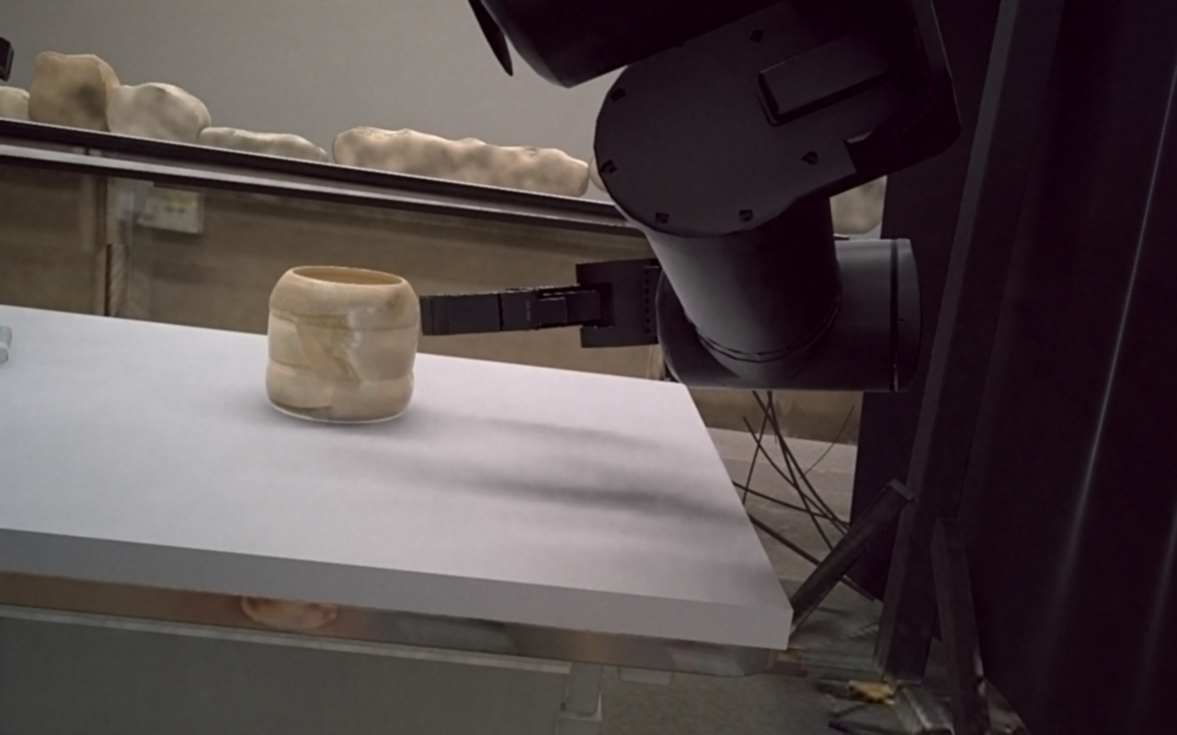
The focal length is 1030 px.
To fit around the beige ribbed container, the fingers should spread 104 mm.
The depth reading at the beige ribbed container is 707 mm.
